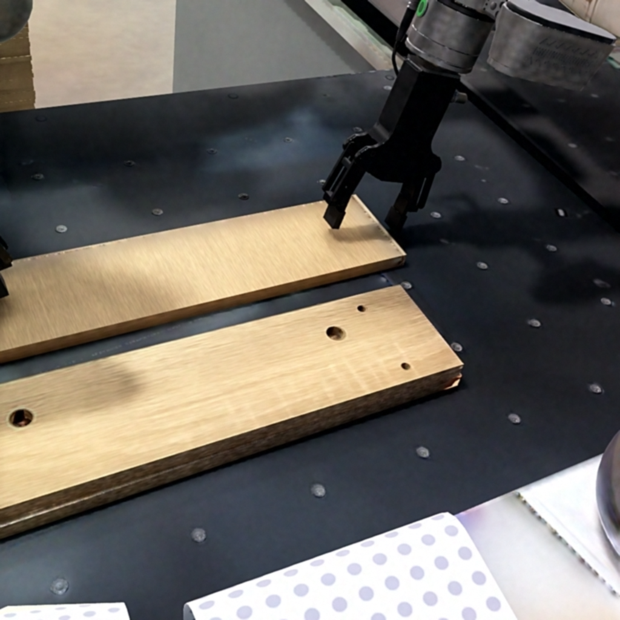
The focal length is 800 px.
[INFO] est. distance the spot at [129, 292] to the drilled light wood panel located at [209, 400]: 12.8 cm
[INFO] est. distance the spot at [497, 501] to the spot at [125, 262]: 35.4 cm
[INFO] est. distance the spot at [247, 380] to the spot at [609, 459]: 24.3 cm
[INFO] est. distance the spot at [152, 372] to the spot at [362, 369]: 14.6 cm
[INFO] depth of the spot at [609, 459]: 38.8 cm
